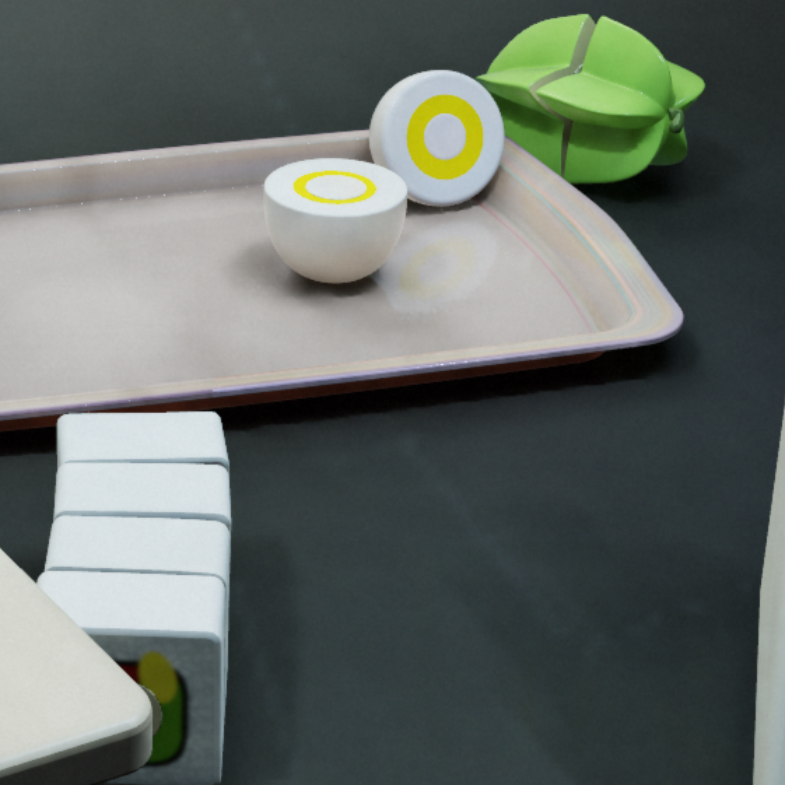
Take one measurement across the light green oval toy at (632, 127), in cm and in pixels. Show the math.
Physical size ≈ 4.0 cm
Endpoints: (571, 75), (673, 163)
Size in pixels = √((673 - 571)² + (163 - 75)²) = 135 px
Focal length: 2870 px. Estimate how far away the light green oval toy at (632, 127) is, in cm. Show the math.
Distance from the camera = focal length · physical size / size in pixels = 2870 · 4.0 / 135 = 85.0 cm
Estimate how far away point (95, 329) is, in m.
0.759
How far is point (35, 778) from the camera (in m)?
0.397
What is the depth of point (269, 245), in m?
0.806
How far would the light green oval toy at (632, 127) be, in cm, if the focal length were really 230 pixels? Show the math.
Distance from the camera = focal length · physical size / size in pixels = 230 · 4.0 / 135 = 6.8 cm
